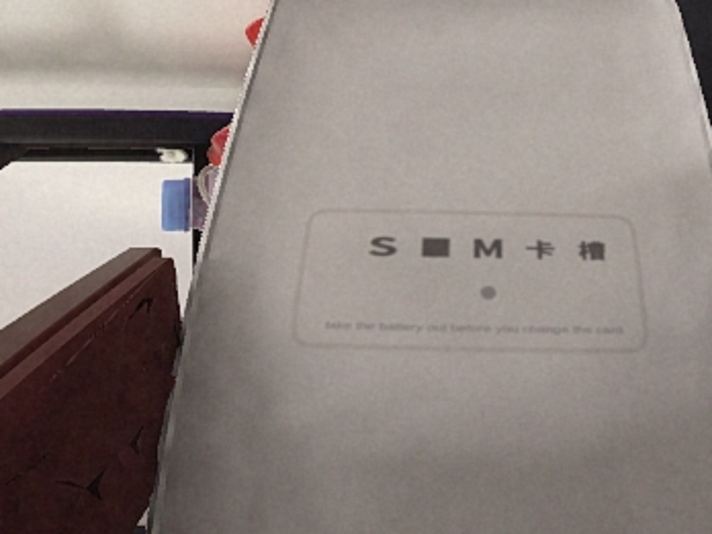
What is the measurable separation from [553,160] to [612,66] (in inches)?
0.83

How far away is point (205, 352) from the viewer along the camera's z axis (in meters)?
0.080

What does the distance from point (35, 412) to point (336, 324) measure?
0.124 ft

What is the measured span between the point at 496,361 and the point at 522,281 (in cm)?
1.0

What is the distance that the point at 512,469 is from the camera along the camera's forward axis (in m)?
0.071

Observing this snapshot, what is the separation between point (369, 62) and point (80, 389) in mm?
65

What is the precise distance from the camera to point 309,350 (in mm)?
80

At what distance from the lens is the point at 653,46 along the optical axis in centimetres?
10.0

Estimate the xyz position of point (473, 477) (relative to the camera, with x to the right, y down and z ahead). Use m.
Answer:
(0.011, 0.021, 0.071)

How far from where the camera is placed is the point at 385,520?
2.74 inches

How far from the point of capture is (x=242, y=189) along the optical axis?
0.092m

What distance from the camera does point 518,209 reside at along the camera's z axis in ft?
0.286

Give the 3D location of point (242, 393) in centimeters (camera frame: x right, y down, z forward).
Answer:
(-1.2, 1.3, 7.8)

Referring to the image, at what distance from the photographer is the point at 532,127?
0.094 meters

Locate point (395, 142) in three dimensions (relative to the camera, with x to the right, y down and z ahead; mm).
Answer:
(5, -16, 95)

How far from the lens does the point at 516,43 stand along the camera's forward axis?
103 millimetres
